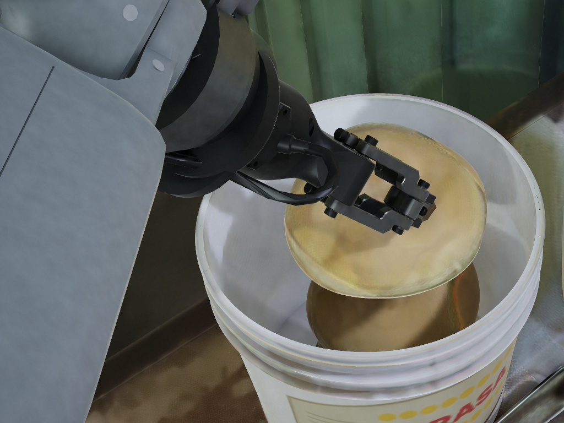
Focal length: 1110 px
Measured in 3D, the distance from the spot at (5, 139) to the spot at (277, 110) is twenty-one centimetres.
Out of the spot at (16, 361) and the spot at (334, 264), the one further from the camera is the spot at (334, 264).
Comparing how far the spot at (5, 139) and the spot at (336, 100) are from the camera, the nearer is the spot at (5, 139).
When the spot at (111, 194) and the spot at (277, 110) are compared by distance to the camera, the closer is the spot at (111, 194).
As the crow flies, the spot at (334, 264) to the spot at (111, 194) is thirty-five centimetres.
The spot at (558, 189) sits ninety-two centimetres from the camera.
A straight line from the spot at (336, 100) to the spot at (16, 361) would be fifty-two centimetres long.
